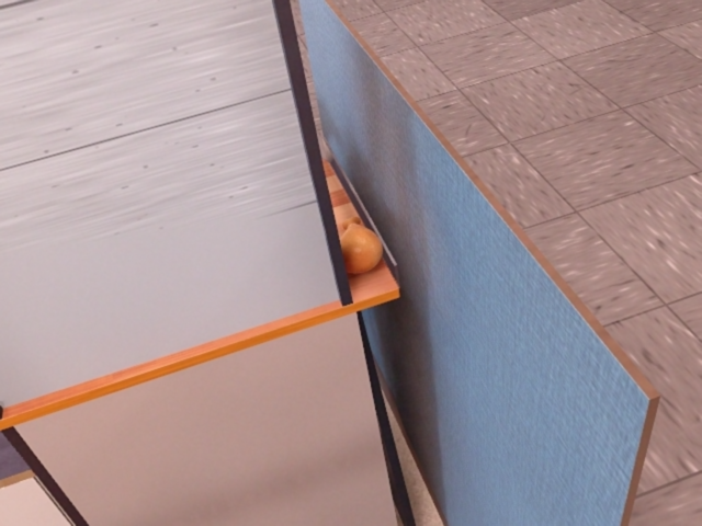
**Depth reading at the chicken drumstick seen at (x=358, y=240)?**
69.7 centimeters.

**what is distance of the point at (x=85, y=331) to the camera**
62.6 centimeters.

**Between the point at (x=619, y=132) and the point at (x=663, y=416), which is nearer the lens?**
The point at (x=663, y=416).

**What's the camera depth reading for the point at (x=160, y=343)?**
66.1 centimeters.

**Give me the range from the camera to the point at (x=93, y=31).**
47.6 centimeters.

